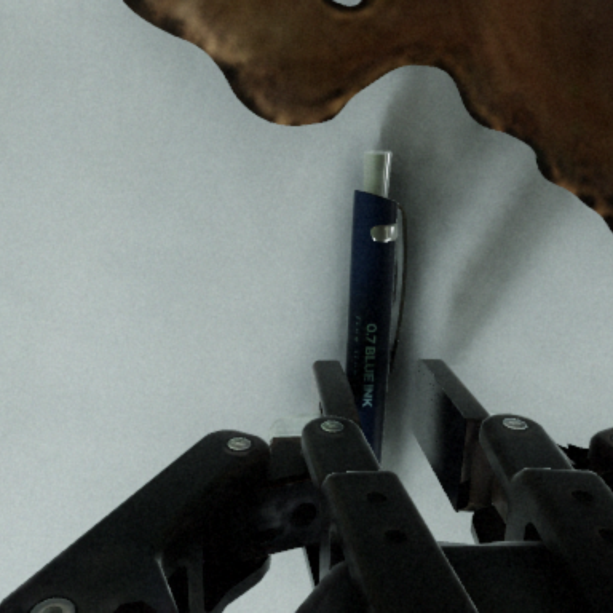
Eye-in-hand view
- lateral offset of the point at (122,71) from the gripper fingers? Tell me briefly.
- For the point at (122,71): 6.5 cm left.
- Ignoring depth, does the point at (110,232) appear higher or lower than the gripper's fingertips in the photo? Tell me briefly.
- The point at (110,232) is higher in the photo.
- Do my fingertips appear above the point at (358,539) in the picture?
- Yes.
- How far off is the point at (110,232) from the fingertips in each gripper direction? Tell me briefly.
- Move 7.0 cm left, 4.2 cm up and 0.9 cm forward.
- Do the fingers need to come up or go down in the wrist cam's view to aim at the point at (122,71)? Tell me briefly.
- Needs to go up.
